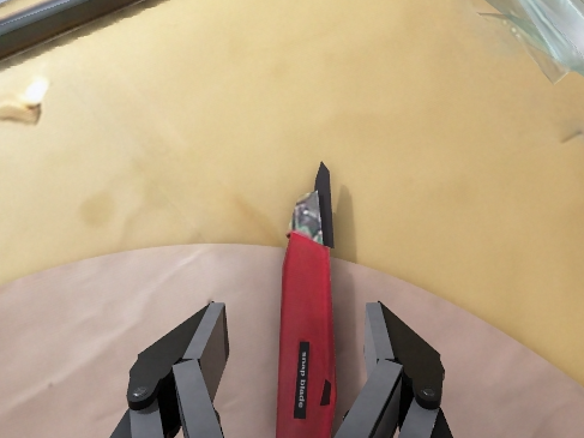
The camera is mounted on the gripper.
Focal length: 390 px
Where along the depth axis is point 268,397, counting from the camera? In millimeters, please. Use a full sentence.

Relative to the camera, point 268,397 sits at a depth of 225mm.

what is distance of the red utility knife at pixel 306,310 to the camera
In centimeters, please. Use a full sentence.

The range from the camera to the red utility knife at pixel 306,310 is 22.6cm.

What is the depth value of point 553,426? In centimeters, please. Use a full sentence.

The z-distance from the camera to point 553,426 is 20.7cm.

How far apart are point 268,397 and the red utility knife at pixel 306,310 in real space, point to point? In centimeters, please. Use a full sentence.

distance from point 268,397 to the red utility knife at pixel 306,310 is roughly 5.4cm

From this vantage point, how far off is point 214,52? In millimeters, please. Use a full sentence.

In this image, the depth of point 214,52 is roughly 311mm.

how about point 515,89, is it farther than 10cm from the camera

Yes.

